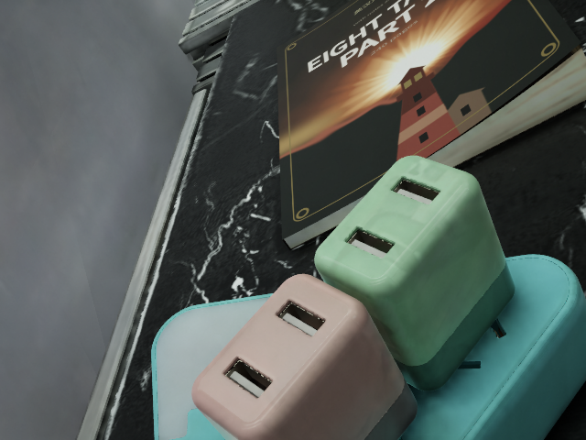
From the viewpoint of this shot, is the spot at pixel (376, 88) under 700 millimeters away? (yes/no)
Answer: Yes.
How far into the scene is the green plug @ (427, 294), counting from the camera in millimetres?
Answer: 204 millimeters.
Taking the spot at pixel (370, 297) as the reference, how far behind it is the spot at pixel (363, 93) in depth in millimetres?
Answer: 231 millimeters.
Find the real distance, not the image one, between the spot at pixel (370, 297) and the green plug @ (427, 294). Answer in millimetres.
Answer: 16 millimeters.
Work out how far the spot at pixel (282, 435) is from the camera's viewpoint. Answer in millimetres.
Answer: 184 millimeters.
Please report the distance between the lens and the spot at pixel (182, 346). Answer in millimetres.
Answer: 274 millimeters.
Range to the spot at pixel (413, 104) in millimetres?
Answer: 387 millimeters.
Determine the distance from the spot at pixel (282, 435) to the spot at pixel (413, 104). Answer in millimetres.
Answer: 232 millimeters.
